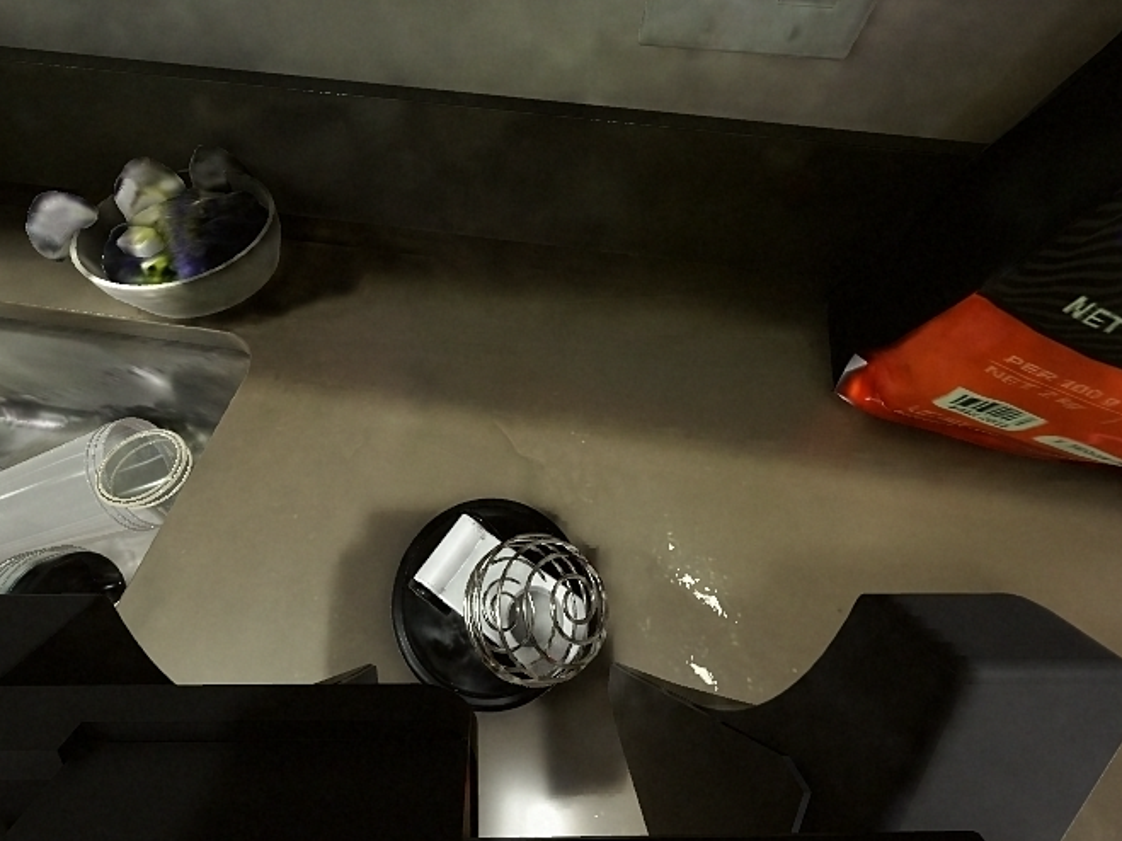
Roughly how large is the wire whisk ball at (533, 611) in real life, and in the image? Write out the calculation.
Real span: about 5.0 cm
Opposite edges: (471, 642), (600, 578)
Apparent span = sqrt((600 - 471)^2 + (642 - 578)^2) = 144 px
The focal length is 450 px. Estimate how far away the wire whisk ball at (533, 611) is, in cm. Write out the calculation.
Depth = focal length * real span / apparent span = 450 * 5.0 / 144 = 15.6 cm
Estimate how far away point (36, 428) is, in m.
0.482
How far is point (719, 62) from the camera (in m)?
0.275
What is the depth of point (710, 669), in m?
0.219
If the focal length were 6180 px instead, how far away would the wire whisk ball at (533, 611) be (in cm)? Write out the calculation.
Depth = focal length * real span / apparent span = 6180 * 5.0 / 144 = 214.6 cm
